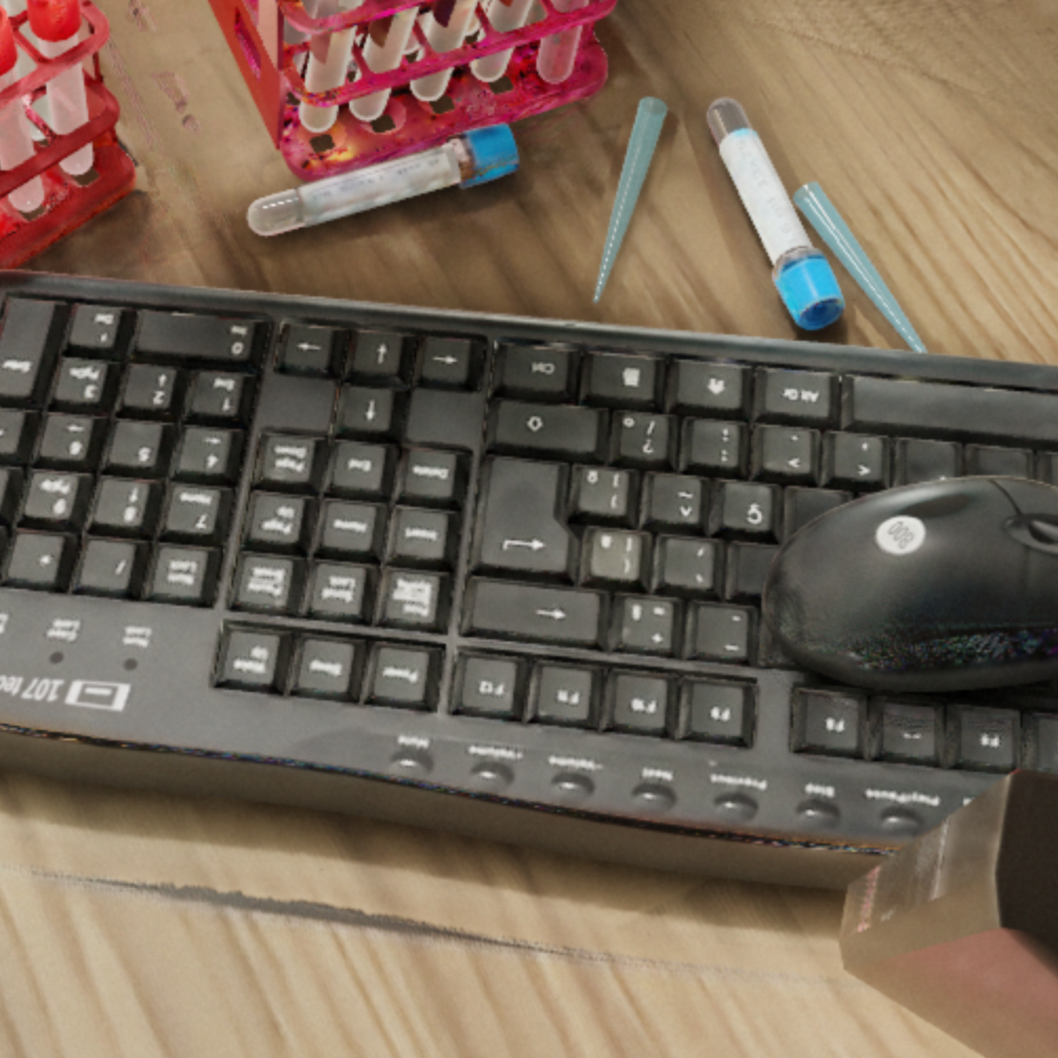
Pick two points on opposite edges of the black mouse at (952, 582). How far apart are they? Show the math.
Actual size ≈ 5.3 cm
Endpoints: (943, 479), (962, 689)
Size in pixels = √((962 − 943)² + (689 − 479)²) = 211 px
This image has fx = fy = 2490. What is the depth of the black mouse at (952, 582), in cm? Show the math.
Distance = focal length × actual size / size in pixels = 2490 × 5.3 / 211 = 62.5 cm
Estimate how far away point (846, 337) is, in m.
0.719
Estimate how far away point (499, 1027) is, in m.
0.612
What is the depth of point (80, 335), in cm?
69.6
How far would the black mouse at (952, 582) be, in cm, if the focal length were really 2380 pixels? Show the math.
Distance = focal length × actual size / size in pixels = 2380 × 5.3 / 211 = 59.8 cm
